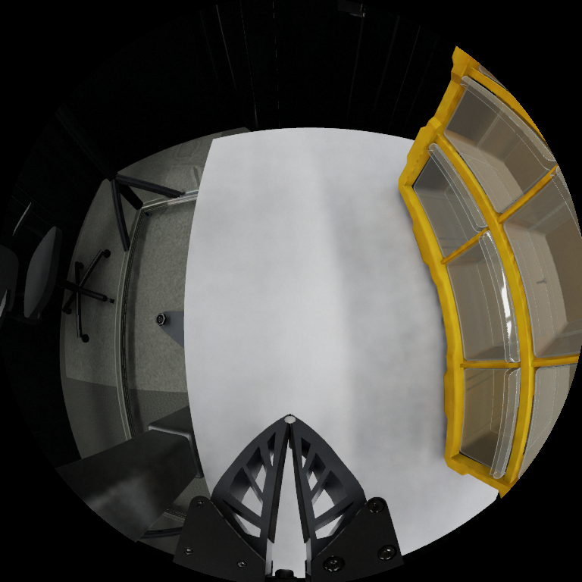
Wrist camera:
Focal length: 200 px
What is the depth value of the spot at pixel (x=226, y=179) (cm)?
25.6 cm

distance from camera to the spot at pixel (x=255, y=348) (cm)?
19.4 cm

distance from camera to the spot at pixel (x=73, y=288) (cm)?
82.0 cm

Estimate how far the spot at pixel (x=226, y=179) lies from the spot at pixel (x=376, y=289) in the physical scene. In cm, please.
25.0 cm

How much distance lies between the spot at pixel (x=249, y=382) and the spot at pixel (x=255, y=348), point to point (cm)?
3.5 cm

